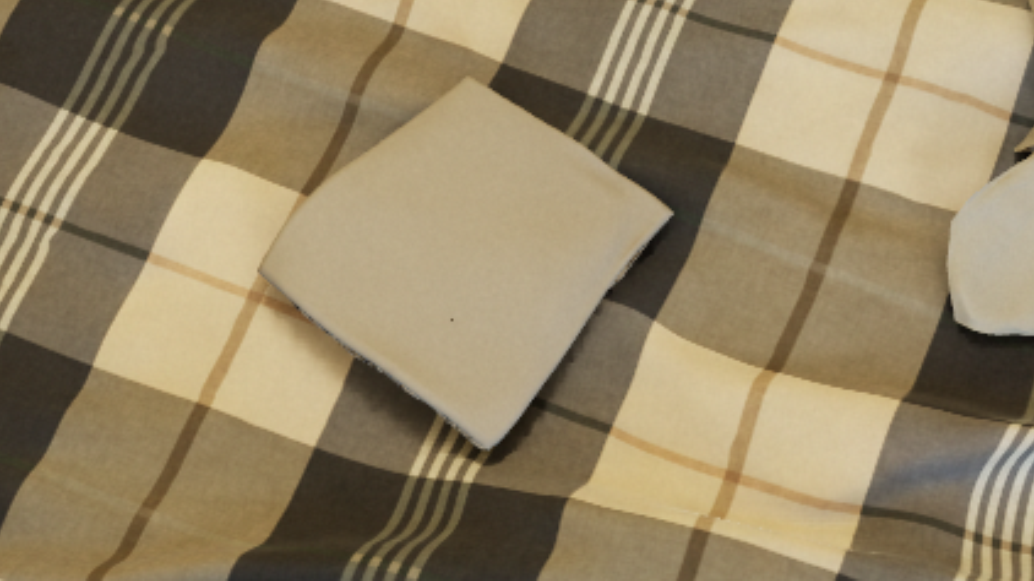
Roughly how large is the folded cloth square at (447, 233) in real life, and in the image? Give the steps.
Actual span ≈ 17.5 cm
Opposite edges: (352, 161), (579, 333)
Apparent span = √((579 - 352)² + (333 - 161)²) = 285 px
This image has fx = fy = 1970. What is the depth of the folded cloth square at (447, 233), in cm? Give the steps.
Distance from the camera = focal length × actual span / apparent span = 1970 × 17.5 / 285 = 121.0 cm
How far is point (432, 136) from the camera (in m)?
1.235
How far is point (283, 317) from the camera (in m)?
1.205
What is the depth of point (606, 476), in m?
1.157
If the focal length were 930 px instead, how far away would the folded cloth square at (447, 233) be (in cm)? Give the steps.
Distance from the camera = focal length × actual span / apparent span = 930 × 17.5 / 285 = 57.1 cm
